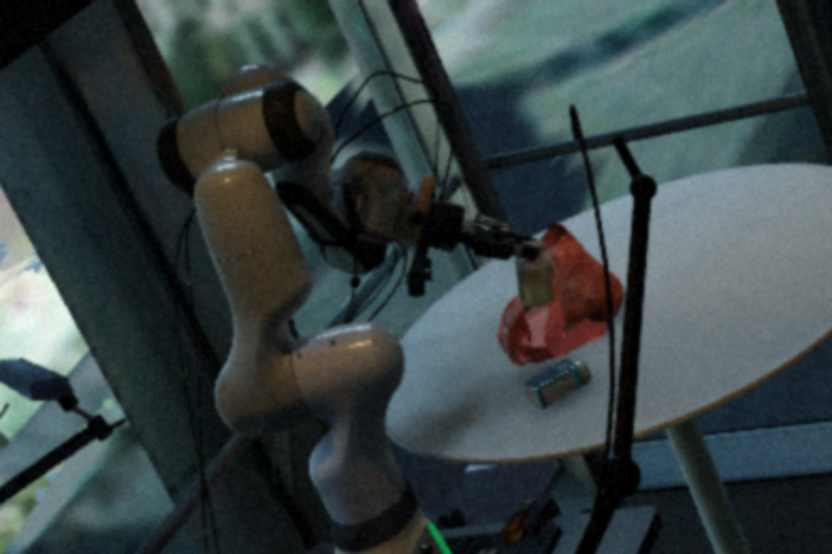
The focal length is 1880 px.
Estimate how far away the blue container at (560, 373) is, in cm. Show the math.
Physical size ~ 10.1 cm
Edges: (529, 398), (586, 365)
Size in the image = sqrt((586 - 529)**2 + (398 - 365)**2) = 66 px
Distance from the camera = focal length * physical size / size in the image = 1880 * 10.1 / 66 = 287.7 cm
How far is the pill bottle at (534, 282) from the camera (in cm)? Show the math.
Physical size ~ 7.5 cm
Edges: (532, 259), (538, 306)
Size in the image = sqrt((538 - 532)**2 + (306 - 259)**2) = 47 px
Distance from the camera = focal length * physical size / size in the image = 1880 * 7.5 / 47 = 300.0 cm
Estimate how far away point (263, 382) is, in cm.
239.5
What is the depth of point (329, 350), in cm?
238.6
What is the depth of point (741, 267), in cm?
302.6
